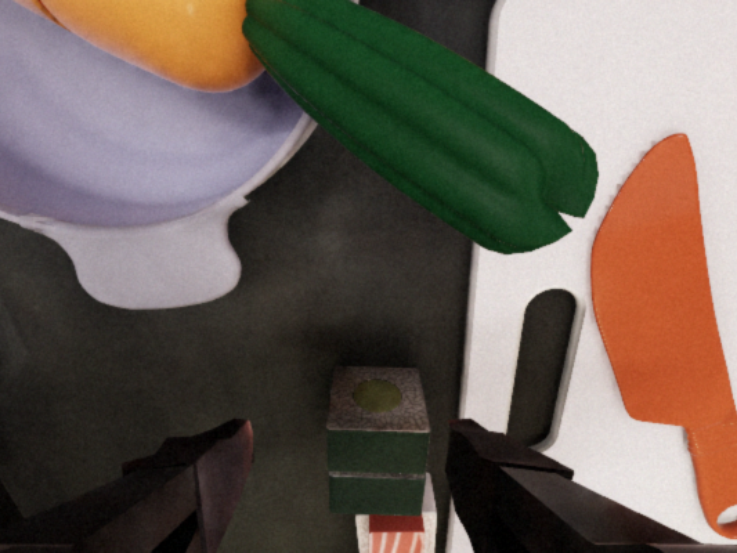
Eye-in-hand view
> Can you see whether the sushi slice near <358, 436> or the orange knife near <689, 383> is farther from the camera?
the orange knife
> Say the depth of the green block near <394, 492>.
14.3 cm
> At what distance from the camera does pixel <429, 479> appear?
18.5 cm
> Is it the case that pixel <700, 484> is closer to the camera than pixel <208, 308>? Yes or no?
no
> From this vantage point, how far off is pixel <509, 474>?
7.1 cm
> Does pixel <62, 219> lie farther from the camera than pixel <647, 412>? Yes or no?
no
> distance camera pixel <669, 367>
15.3 cm
